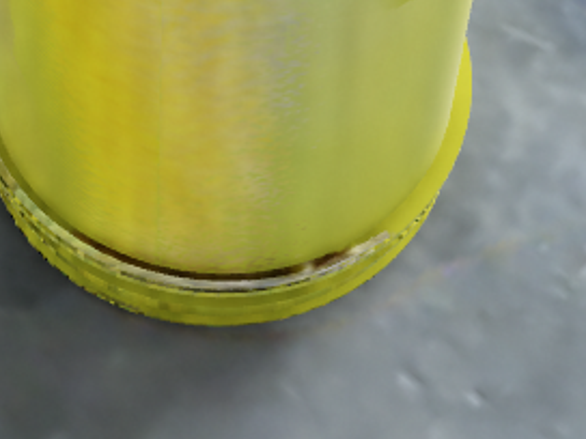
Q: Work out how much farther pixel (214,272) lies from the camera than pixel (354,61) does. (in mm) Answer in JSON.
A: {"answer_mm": 160}
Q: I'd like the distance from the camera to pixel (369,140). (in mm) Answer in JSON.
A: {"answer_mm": 841}
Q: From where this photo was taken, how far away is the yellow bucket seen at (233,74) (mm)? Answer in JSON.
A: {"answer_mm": 746}
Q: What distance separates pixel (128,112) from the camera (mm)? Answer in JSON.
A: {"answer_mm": 792}
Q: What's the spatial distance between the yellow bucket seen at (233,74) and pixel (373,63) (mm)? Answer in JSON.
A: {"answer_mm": 74}
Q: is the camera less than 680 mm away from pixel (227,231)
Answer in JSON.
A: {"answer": false}
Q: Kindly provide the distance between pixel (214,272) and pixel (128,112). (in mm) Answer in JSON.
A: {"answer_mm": 159}
